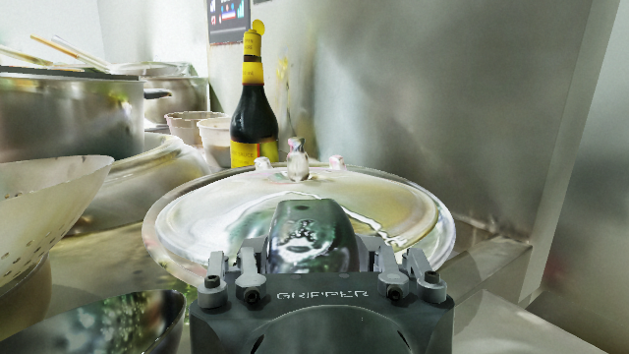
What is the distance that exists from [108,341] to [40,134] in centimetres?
37.3

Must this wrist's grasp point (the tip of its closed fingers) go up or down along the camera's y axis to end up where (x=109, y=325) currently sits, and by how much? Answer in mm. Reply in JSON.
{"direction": "down", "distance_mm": 73}

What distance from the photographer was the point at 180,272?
0.24 metres

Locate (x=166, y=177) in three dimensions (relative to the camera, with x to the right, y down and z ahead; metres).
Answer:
(-0.232, 0.001, 0.525)

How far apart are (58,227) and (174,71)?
42.93 inches

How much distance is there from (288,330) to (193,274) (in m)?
0.18

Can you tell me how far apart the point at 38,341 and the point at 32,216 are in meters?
0.11

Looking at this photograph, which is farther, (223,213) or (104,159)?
(104,159)

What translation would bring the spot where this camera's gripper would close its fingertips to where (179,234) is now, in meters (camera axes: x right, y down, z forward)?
(-0.106, 0.006, 0.036)

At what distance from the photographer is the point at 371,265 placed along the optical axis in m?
0.17

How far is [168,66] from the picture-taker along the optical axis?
45.53 inches

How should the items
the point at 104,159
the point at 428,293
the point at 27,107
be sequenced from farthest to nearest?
1. the point at 27,107
2. the point at 104,159
3. the point at 428,293

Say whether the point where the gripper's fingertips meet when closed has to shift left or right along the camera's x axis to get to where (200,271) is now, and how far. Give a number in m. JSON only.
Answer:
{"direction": "left", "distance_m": 0.091}

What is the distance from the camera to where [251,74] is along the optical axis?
56.8 cm

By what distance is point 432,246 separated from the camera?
0.30 meters

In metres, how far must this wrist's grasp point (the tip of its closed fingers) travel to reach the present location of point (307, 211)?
0.02

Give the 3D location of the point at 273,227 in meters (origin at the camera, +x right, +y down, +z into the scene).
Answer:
(-0.026, 0.032, 0.213)

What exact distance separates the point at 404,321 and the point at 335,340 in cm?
3.9

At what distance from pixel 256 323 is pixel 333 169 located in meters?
0.31

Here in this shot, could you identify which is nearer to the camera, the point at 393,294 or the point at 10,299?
the point at 393,294

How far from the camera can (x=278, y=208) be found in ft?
0.80

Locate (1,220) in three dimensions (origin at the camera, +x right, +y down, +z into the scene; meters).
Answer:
(-0.164, 0.023, 0.175)

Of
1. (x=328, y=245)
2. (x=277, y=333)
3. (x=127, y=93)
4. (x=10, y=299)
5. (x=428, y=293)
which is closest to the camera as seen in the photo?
(x=277, y=333)

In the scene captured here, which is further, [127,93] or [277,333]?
[127,93]

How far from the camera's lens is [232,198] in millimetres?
300

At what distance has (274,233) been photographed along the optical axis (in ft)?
0.67

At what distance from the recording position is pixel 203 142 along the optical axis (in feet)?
2.38
